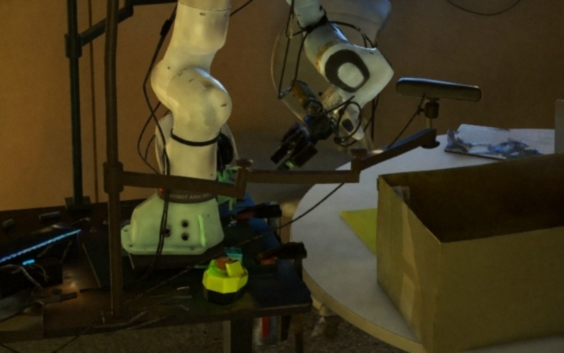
<question>Which one is deeper in the image, the spot at [447, 163] or the yellow-green faceted block near [220, 277]?</question>
<answer>The spot at [447, 163].</answer>
<question>What depth would a depth sensor at the camera report for the spot at [390, 294]?</question>
<answer>3.6 meters or so.</answer>
<question>Along the viewing direction, how far away is the spot at [463, 4]?</question>
<answer>5.2 meters from the camera.</answer>
<question>Distance of the spot at [418, 1] from the lens?</question>
<answer>Looks like 5.2 meters.</answer>
<question>For this image, determine the depth of the spot at [197, 34].</question>
<answer>The spot at [197, 34] sits about 3.4 meters away.</answer>
<question>Could you work out the distance between the spot at [341, 248] and the spot at [197, 34]?</question>
<answer>They're about 0.7 meters apart.</answer>
<question>I'm wondering how far the spot at [418, 1] is from the yellow-green faceted block near [220, 277].</question>
<answer>That's roughly 2.1 meters.</answer>
<question>what depth is the spot at [153, 225] at</question>
<answer>The spot at [153, 225] sits about 3.5 meters away.</answer>
